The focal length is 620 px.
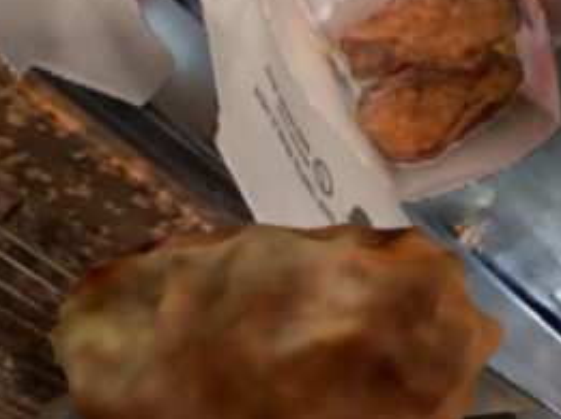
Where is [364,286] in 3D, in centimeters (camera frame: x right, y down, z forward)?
(0.9, 0.9, 6.7)

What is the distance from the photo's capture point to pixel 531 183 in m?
0.458

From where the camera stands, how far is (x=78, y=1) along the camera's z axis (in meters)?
0.235

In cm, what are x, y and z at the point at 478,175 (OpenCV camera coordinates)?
(12.6, -2.0, 37.9)

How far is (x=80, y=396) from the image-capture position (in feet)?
0.216

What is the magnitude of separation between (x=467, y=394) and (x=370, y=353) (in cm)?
1.5

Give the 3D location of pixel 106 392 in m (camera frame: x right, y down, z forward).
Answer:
(-0.020, 0.021, 0.066)

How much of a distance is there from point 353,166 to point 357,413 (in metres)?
0.295

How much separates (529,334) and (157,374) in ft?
1.596

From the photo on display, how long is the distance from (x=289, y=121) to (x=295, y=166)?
0.028 metres

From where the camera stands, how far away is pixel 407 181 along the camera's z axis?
39.6 cm

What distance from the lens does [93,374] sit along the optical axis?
0.220 feet

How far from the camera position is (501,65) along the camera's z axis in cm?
34.7

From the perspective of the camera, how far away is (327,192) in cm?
30.9

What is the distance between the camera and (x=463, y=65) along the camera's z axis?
1.144 ft

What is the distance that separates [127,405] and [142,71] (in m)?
0.204

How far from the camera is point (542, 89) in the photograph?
36.0 centimetres
